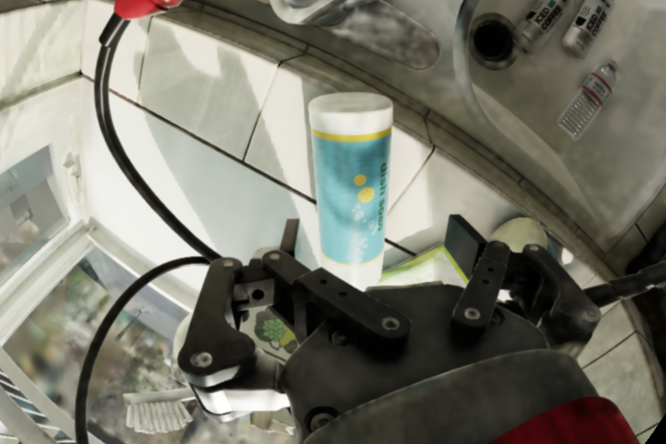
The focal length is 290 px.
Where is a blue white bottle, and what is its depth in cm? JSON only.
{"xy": [343, 160], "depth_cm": 19.5}
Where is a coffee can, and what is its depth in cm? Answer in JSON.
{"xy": [589, 30], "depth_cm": 28.8}
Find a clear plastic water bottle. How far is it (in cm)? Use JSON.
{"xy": [591, 105], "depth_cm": 35.1}
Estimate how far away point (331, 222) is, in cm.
22.8
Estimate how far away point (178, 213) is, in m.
0.366
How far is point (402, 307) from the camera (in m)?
0.086
